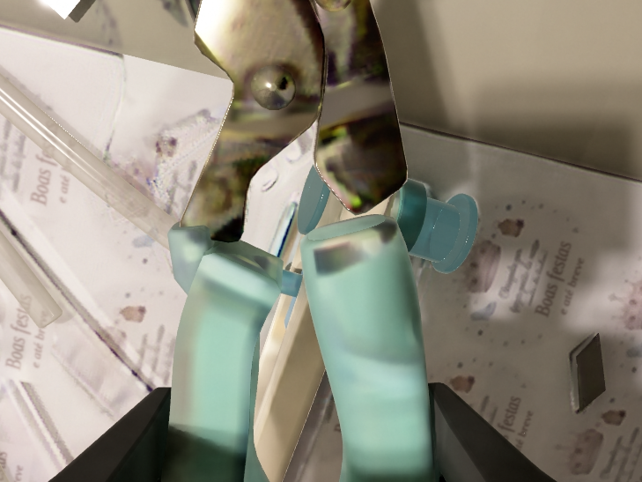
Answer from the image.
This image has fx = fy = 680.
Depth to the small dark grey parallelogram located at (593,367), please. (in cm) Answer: 19.6 cm.
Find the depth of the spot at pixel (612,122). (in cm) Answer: 18.6 cm.
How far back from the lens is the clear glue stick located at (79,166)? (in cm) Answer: 16.9 cm.
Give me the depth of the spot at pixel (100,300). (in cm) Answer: 18.7 cm.
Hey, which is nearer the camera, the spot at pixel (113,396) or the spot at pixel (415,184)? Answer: The spot at pixel (415,184).
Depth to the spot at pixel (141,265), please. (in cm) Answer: 18.6 cm.
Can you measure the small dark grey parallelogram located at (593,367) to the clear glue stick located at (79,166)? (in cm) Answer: 15.2 cm.
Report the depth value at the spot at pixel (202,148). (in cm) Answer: 17.9 cm.
